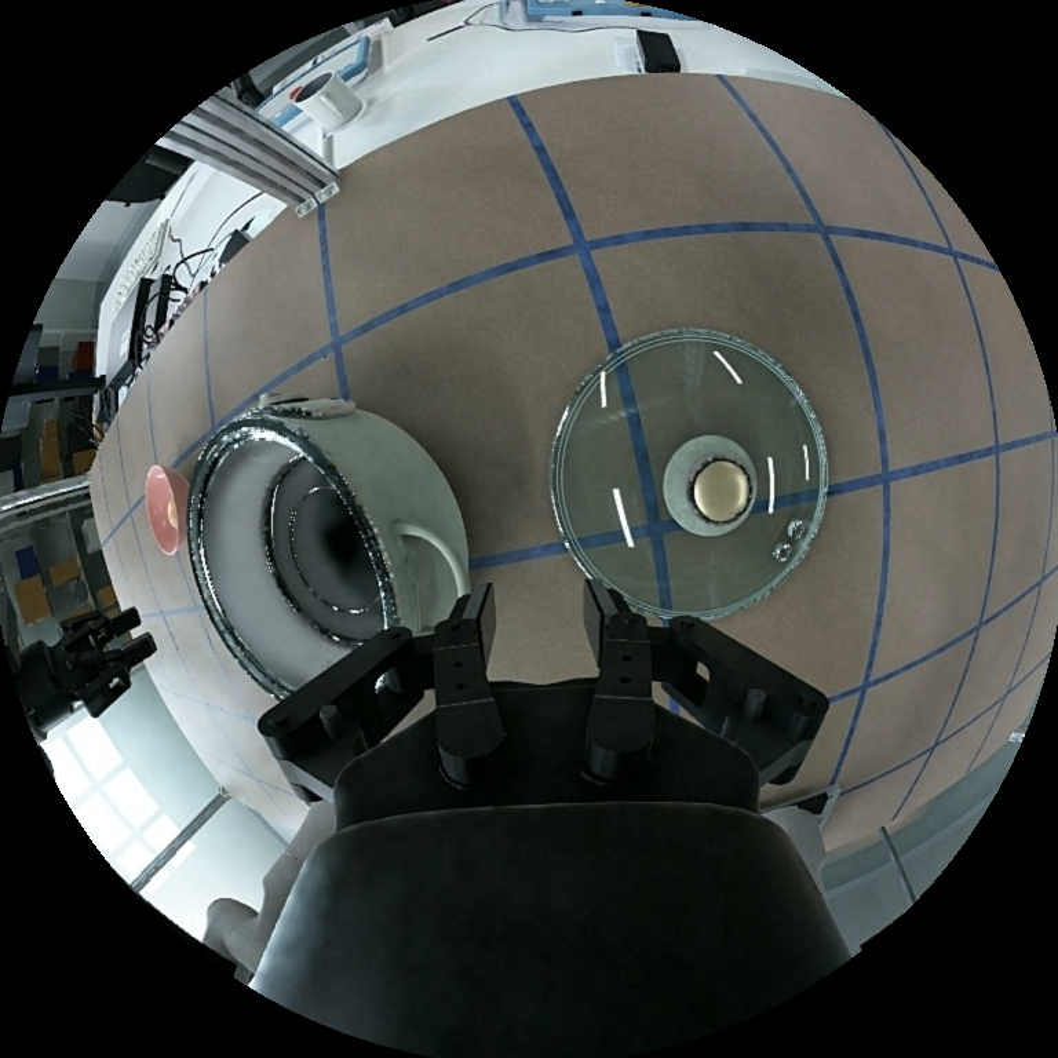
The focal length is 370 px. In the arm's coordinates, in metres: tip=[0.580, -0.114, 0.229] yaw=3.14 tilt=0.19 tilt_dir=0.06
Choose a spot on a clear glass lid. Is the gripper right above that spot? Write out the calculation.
Clear glass lid: pixel (670, 471)
Going straight down, the gripper lands at: (569, 526)
Error right in the image: about 0.074 m
Error up in the image: about 0.045 m
Image right, in the arm's axes = (cos(yaw), sin(yaw)) = (cos(3.14), sin(3.14)) = (-1.000, 0.002)
Image up, in the arm's axes = (-sin(yaw), cos(yaw)) = (-0.002, -1.000)
Move = error right * image right + error up * image up = 0.074 * (-1.000, 0.002) + 0.045 * (-0.002, -1.000) = (-0.074, -0.045) m
Target = tip + move = (0.580, -0.114) + (-0.074, -0.045) = (0.506, -0.159) m
Distance to move = sqrt((-0.074)^2 + (-0.045)^2) = 0.087 m
Lined up (within 0.02 m)? 0.087 >= 0.02, so no
